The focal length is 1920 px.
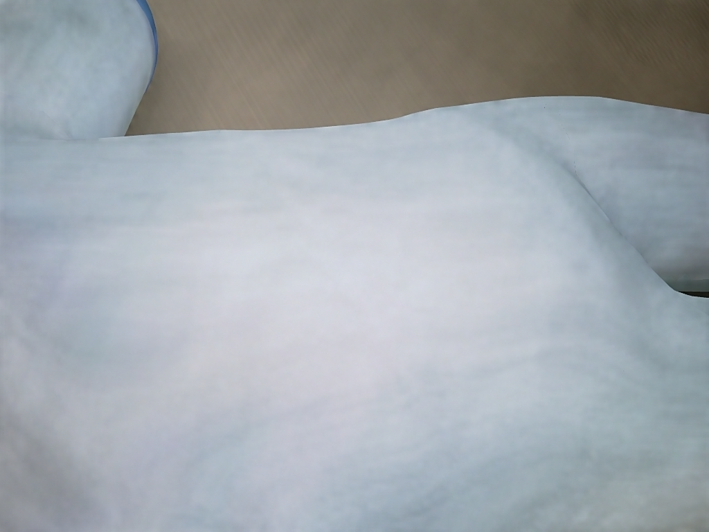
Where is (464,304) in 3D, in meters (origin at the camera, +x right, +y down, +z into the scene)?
(0.025, 0.009, 0.443)

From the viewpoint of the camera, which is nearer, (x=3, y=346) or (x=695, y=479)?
(x=3, y=346)

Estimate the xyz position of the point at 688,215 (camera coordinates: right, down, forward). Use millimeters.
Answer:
(94, -14, 539)

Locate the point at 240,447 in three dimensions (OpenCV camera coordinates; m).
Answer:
(-0.024, 0.038, 0.406)

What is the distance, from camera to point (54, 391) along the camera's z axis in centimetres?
40.2

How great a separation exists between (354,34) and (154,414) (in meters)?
0.31

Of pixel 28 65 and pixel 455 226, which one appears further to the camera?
pixel 28 65

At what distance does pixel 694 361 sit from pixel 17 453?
0.16 m

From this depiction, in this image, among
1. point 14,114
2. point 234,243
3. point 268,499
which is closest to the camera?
point 268,499

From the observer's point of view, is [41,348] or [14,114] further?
[14,114]

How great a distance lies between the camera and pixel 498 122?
1.687ft

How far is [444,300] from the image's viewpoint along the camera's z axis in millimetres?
441

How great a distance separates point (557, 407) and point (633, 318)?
0.107 ft

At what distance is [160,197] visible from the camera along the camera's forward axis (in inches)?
17.52

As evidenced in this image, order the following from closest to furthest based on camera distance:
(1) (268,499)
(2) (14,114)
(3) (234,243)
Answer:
(1) (268,499) → (3) (234,243) → (2) (14,114)

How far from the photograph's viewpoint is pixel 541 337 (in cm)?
44.5

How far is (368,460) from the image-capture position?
41.6cm

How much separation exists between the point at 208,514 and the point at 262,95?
278mm

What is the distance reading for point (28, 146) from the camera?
0.47 m

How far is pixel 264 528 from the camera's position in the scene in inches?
15.90

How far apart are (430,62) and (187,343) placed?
0.29 m

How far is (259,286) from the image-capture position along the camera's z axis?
0.43 metres

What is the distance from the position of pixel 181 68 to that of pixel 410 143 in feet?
0.61
